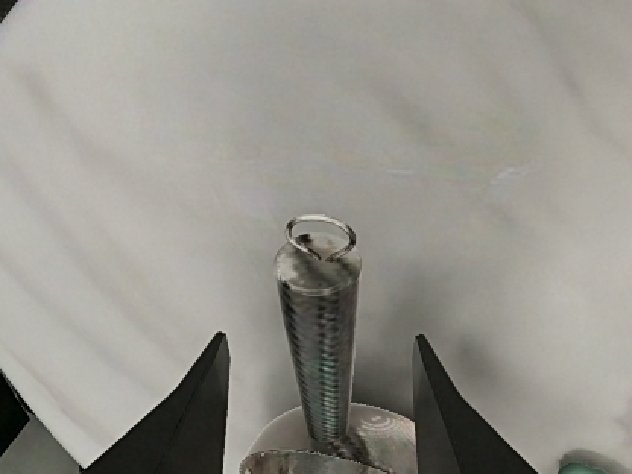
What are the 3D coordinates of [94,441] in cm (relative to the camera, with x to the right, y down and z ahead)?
(-18.5, 17.3, 27.6)

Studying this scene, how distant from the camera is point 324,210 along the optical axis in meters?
0.151

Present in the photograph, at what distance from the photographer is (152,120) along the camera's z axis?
5.98 inches

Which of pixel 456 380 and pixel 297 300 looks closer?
pixel 297 300

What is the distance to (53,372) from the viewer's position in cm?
24.9

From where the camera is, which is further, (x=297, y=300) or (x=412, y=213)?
(x=412, y=213)

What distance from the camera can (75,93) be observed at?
15.5cm

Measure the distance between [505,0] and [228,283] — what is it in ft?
0.509

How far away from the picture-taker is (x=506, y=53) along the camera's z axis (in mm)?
114

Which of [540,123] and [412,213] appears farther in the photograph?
[412,213]

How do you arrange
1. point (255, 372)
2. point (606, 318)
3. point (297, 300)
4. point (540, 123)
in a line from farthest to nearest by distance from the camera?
point (255, 372) > point (606, 318) > point (540, 123) > point (297, 300)

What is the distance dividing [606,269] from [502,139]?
0.073m

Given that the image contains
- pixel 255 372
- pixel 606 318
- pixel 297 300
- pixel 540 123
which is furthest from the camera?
pixel 255 372

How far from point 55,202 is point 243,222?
11.1cm

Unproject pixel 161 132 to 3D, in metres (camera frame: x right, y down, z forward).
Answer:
(-0.063, -0.041, 0.153)

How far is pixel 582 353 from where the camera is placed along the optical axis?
0.496 ft

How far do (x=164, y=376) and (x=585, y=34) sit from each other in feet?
0.837

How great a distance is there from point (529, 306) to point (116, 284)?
19.5 cm

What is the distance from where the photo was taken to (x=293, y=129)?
0.463 feet

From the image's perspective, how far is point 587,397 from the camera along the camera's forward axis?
16.0cm

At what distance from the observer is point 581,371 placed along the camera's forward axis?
0.509ft

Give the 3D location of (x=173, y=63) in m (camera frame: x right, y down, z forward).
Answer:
(-0.056, -0.066, 0.141)

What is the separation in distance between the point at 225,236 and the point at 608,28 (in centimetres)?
16.8
